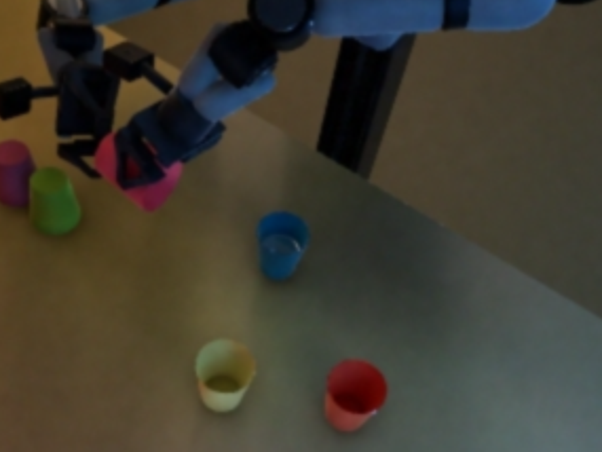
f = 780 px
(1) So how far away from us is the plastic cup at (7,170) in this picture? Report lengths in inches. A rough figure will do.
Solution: 45 in
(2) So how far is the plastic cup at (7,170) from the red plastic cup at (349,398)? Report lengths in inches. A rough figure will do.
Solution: 23 in
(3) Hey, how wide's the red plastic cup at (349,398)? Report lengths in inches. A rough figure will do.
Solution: 3 in
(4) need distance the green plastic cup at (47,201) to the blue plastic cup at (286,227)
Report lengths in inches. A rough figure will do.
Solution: 14 in
